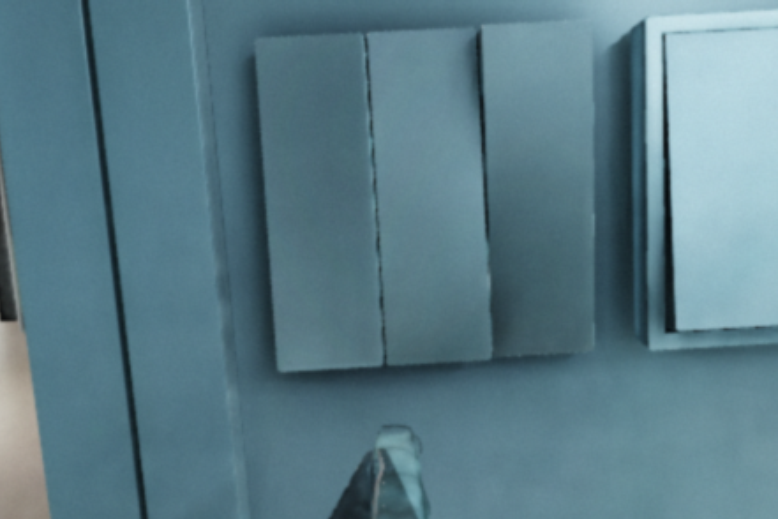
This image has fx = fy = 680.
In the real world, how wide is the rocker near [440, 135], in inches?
1.1 inches
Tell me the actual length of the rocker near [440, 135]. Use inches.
3.3 inches
